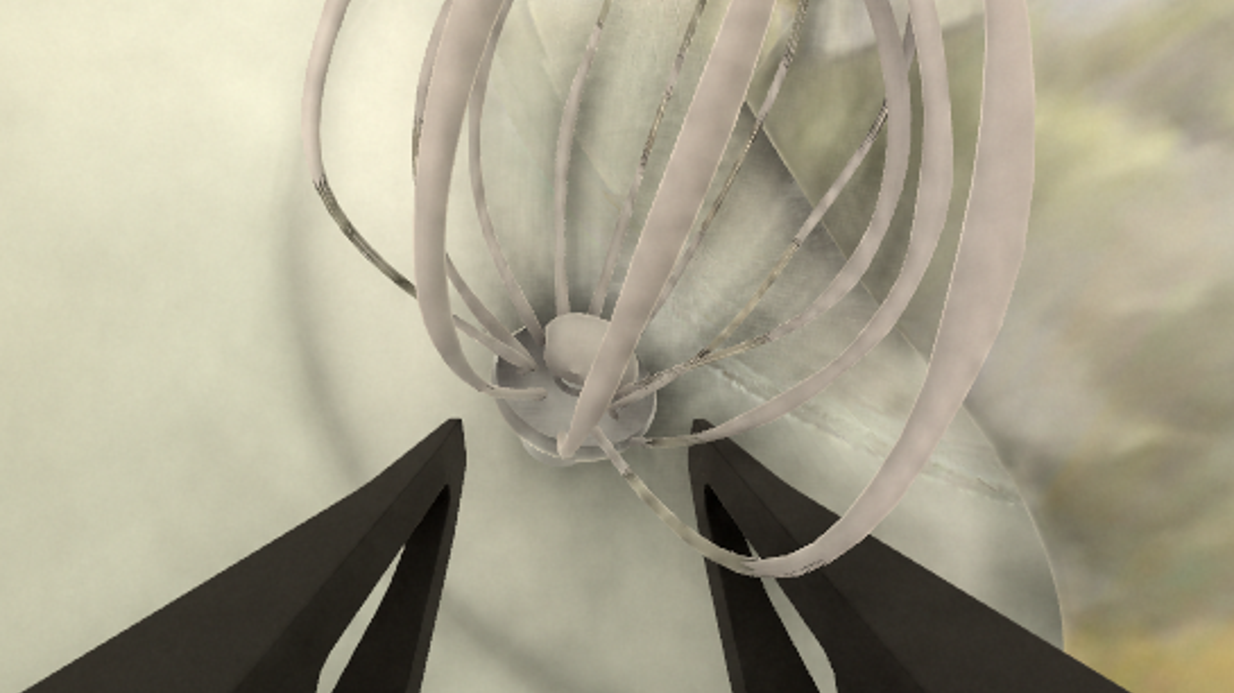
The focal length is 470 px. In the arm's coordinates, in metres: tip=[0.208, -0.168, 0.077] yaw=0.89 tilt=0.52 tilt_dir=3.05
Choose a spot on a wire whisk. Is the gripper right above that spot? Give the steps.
Wire whisk: at (580, 368)
Going straight down, the gripper lands at: (597, 417)
Offset right in the picture ≈ 0.000 m
Offset up in the picture ≈ 0.017 m
Picture right, in the arm's axes = (cos(yaw), sin(yaw)) = (cos(0.89), sin(0.89)) = (0.629, 0.777)
Picture up, in the arm's axes = (-sin(yaw), cos(yaw)) = (-0.777, 0.629)
Move = offset right × picture right + offset up × picture up = 0.000 × (0.629, 0.777) + 0.017 × (-0.777, 0.629) = (-0.013, 0.011) m
New position = tip + move = (0.208, -0.168) + (-0.013, 0.011) = (0.195, -0.157) m
Distance to move = √((-0.013)² + 0.011²) = 0.017 m
Lined up (within 0.02 m)? 0.017 < 0.02, so yes
